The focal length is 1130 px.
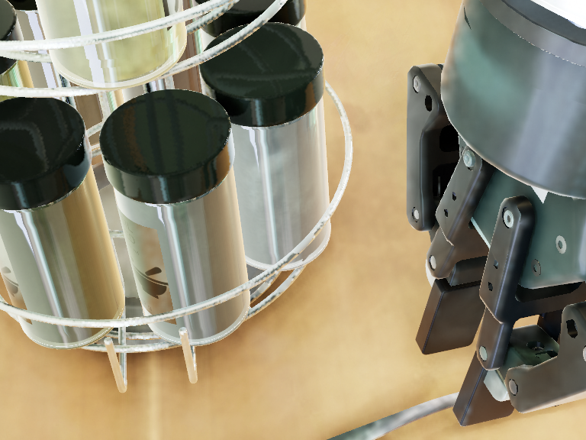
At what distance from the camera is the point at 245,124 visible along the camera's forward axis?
39.3 centimetres

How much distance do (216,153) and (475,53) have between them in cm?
10.3

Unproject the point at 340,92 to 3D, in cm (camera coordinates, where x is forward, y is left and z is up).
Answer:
(55.0, -2.3, 6.2)

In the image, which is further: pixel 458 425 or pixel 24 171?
pixel 458 425

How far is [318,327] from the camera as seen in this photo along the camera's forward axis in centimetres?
45.8

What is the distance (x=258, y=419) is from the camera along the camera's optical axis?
0.431 m

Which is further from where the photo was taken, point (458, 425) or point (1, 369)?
point (1, 369)

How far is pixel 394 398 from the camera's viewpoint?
43.2 cm

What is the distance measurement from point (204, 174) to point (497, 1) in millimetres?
124

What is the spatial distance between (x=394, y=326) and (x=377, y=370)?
2.2 centimetres

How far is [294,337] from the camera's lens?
1.495 ft

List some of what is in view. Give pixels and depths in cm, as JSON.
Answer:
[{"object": "spice rack", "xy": [130, 341], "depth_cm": 45.6}]

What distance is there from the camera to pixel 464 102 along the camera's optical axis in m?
0.307

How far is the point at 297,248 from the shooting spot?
418mm

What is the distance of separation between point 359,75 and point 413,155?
16.7 centimetres

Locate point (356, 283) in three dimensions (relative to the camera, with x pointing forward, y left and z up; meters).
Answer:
(0.471, -0.026, -0.026)

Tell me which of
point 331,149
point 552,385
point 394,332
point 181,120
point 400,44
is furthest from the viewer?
point 400,44

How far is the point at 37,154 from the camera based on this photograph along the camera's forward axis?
1.219 feet
